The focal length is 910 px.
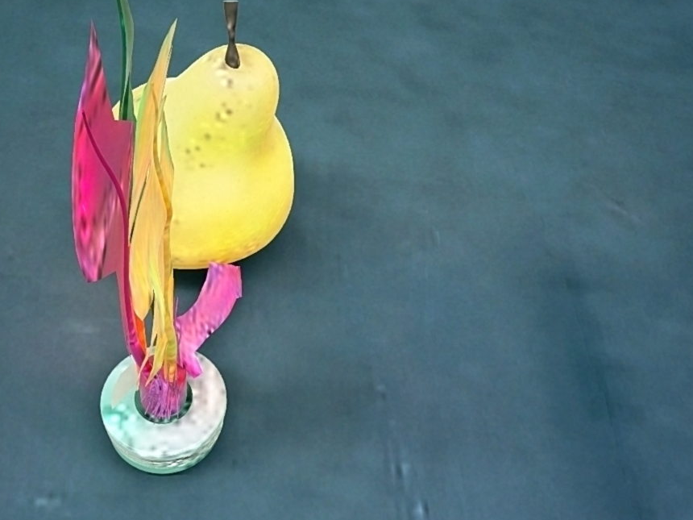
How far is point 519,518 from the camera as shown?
31.3cm

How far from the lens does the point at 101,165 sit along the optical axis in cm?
14.9

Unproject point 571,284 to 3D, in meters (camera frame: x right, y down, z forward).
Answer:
(0.092, 0.010, 0.373)

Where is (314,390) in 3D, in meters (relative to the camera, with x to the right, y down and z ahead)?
(-0.012, 0.047, 0.329)

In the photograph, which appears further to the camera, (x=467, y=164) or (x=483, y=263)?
(x=467, y=164)

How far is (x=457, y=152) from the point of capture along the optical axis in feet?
1.33

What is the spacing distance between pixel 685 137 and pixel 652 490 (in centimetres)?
18.1

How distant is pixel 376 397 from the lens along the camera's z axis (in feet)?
1.09

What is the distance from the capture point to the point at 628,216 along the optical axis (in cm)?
39.8

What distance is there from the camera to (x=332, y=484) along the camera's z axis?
1.018 feet

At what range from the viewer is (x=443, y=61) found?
436mm

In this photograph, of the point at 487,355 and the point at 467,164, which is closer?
the point at 487,355

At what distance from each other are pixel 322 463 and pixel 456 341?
7.3cm

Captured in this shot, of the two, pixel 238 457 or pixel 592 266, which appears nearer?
pixel 238 457

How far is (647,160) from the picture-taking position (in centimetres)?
41.8

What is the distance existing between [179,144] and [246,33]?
5.88 inches

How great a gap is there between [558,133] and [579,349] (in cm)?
11.3
